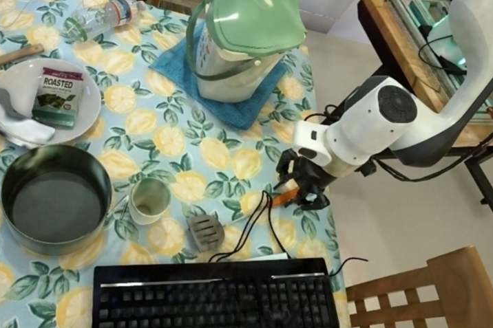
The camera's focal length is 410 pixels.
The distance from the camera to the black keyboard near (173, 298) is 69.8 cm.
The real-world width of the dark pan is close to 18.4 cm.
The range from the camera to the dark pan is 74.5 cm.
